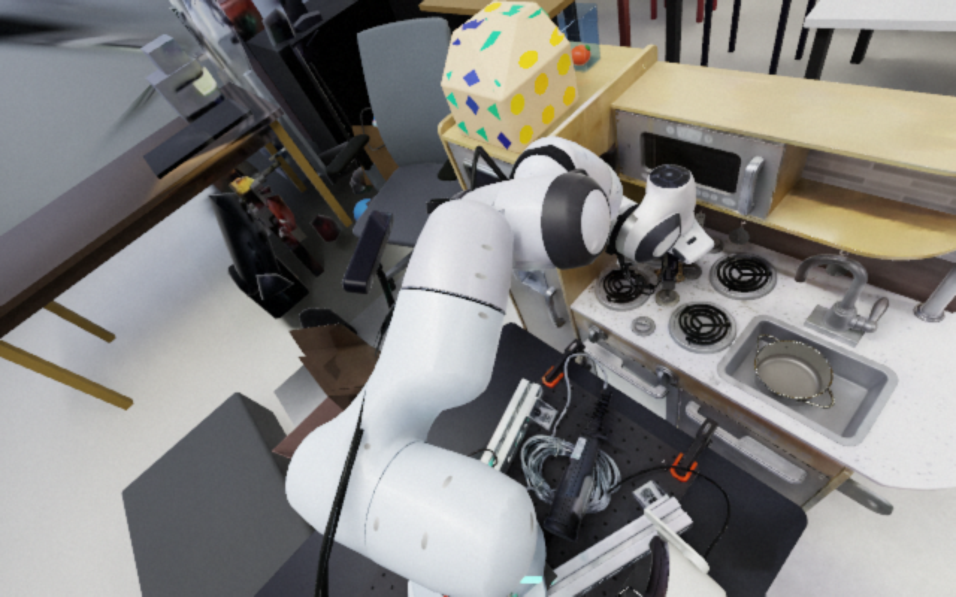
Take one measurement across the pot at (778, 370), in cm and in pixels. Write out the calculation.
True size ≈ 13.5 cm
Edges: (792, 405), (797, 341)
Apparent size = sqrt((797 - 792)^2 + (405 - 341)^2) = 64 px
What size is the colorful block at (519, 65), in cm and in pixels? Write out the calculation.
True size ≈ 24.7 cm
Edges: (454, 119), (561, 31)
Apparent size = sqrt((561 - 454)^2 + (119 - 31)^2) = 139 px
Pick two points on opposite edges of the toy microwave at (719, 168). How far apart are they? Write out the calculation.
True size ≈ 30.3 cm
Edges: (618, 147), (776, 181)
Apparent size = sqrt((776 - 618)^2 + (181 - 147)^2) = 162 px
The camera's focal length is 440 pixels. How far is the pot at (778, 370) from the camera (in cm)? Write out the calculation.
Depth = focal length * true size / apparent size = 440 * 13.5 / 64 = 92.8 cm
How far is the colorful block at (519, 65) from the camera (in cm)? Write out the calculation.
Depth = focal length * true size / apparent size = 440 * 24.7 / 139 = 78.2 cm
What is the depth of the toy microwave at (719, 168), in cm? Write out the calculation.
Depth = focal length * true size / apparent size = 440 * 30.3 / 162 = 82.3 cm
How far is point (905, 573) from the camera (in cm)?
105.3
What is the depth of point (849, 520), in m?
1.142
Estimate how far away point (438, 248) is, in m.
0.412
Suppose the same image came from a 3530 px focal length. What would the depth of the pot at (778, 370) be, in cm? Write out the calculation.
Depth = focal length * true size / apparent size = 3530 * 13.5 / 64 = 744.6 cm
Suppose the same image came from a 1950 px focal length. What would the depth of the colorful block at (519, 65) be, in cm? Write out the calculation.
Depth = focal length * true size / apparent size = 1950 * 24.7 / 139 = 346.5 cm
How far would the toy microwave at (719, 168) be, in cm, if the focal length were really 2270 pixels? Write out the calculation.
Depth = focal length * true size / apparent size = 2270 * 30.3 / 162 = 424.6 cm
